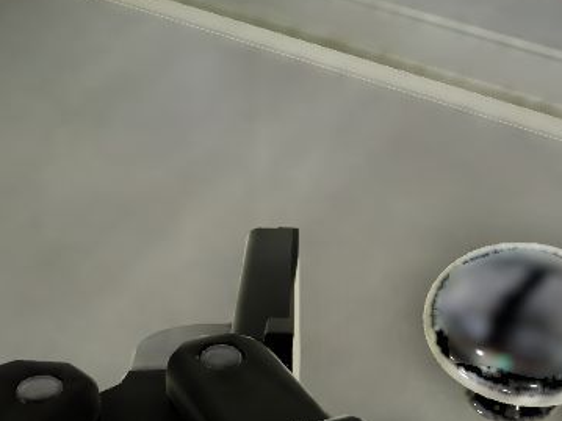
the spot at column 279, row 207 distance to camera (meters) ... 0.21
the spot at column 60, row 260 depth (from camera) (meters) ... 0.20
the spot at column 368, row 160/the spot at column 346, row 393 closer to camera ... spot at column 346, row 393
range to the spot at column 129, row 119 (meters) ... 0.23
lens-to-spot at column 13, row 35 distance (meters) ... 0.25
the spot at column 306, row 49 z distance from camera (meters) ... 0.25
